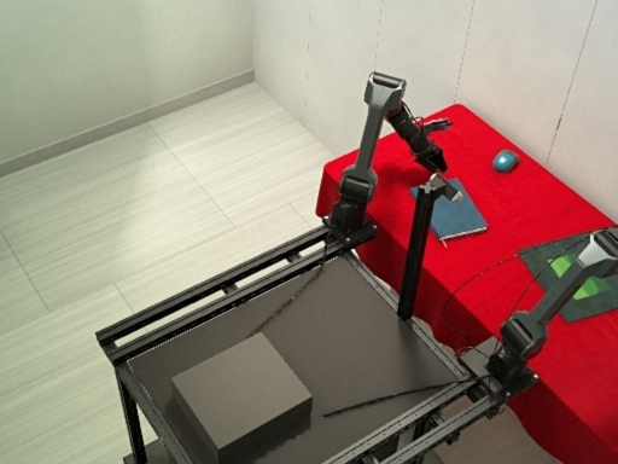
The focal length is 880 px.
For this photo, is the spot at (267, 325) or the spot at (610, 268) closer to the camera?
The spot at (610, 268)

How far is the spot at (248, 131) away from the spot at (267, 325)?
6 feet

Which one is deeper in the image, the spot at (248, 131) or the spot at (261, 344)?
The spot at (248, 131)

How distant is the spot at (600, 380) from the spot at (261, 344)?
3 feet

How far is the spot at (388, 81) from me, looking through this camera?
8 feet

From the camera, how far is the spot at (575, 370)?
7 feet

depth of the spot at (600, 380)
7 feet

